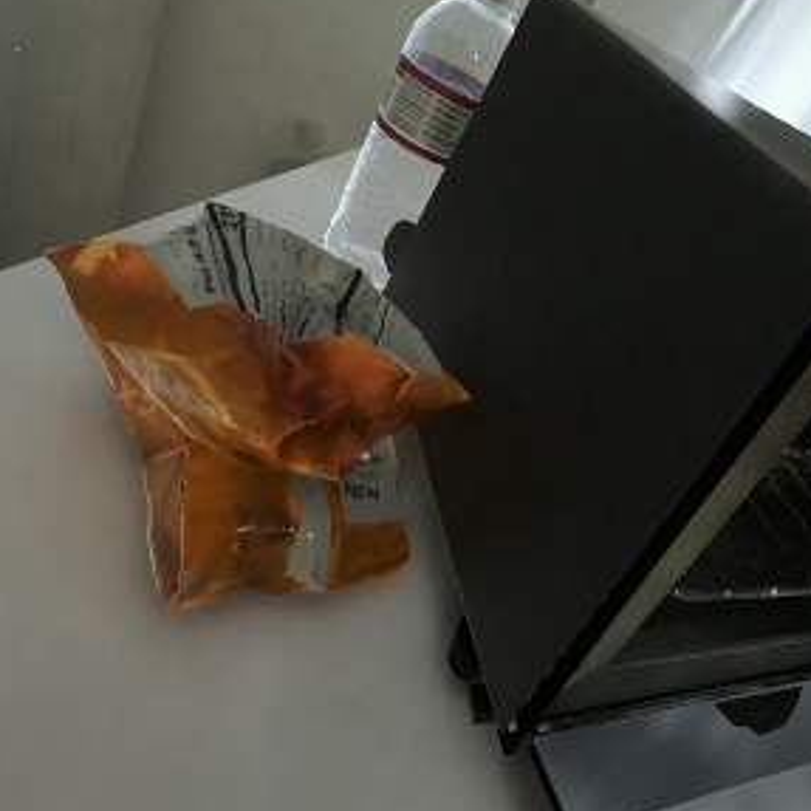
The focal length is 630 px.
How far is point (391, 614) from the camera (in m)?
0.239
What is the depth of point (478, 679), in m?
0.231
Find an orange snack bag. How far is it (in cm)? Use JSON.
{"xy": [252, 374], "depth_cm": 18.2}
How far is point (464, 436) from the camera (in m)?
0.247
